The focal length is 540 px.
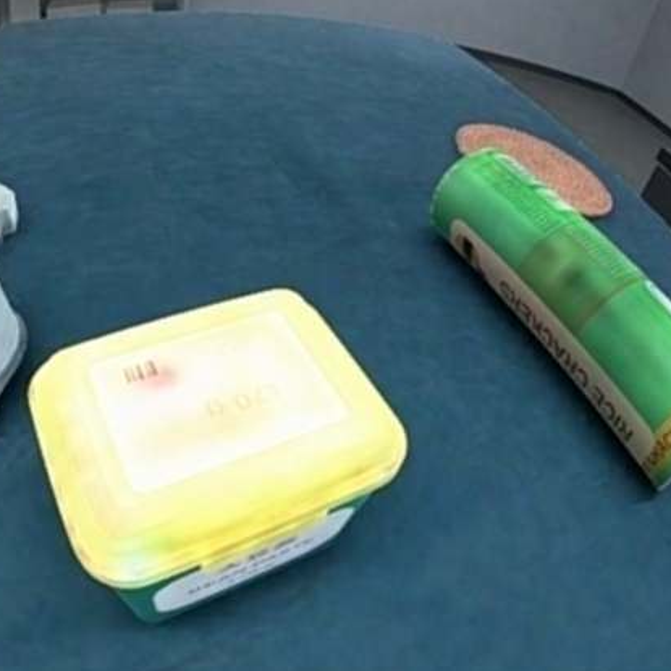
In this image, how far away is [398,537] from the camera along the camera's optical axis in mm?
189

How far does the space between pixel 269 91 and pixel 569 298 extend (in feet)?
1.157

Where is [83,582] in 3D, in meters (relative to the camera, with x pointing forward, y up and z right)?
(0.152, -0.080, -0.084)

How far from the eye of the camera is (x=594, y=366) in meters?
0.232

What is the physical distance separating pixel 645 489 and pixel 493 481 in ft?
0.287

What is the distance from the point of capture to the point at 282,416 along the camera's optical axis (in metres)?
0.127

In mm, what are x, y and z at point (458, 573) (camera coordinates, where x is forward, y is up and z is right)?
(182, -86, 46)

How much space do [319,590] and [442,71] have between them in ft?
2.137

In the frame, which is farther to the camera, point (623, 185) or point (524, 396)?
point (623, 185)

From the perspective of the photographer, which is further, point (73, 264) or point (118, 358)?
point (73, 264)

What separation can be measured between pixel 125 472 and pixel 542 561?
16.4 cm

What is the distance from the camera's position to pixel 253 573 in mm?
153

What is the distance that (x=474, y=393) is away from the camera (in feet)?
0.813

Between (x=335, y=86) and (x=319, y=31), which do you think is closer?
(x=335, y=86)

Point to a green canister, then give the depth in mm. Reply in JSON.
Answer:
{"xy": [616, 311], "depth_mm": 225}

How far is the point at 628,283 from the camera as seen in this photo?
230mm

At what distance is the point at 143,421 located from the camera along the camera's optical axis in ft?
0.385

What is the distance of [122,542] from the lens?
0.323ft
